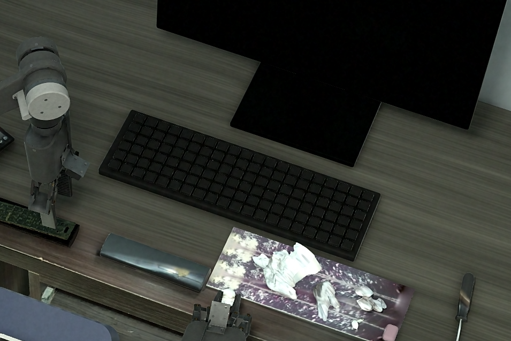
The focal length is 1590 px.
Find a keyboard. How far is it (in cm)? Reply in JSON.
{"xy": [171, 163], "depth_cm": 258.2}
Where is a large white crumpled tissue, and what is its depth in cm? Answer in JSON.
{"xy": [280, 272], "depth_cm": 247.7}
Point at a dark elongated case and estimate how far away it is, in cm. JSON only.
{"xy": [159, 267], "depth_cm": 247.3}
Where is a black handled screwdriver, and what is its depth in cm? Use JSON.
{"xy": [466, 285], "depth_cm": 249.0}
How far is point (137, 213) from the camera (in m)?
2.55
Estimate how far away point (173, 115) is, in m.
2.67
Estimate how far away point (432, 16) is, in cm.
238.4
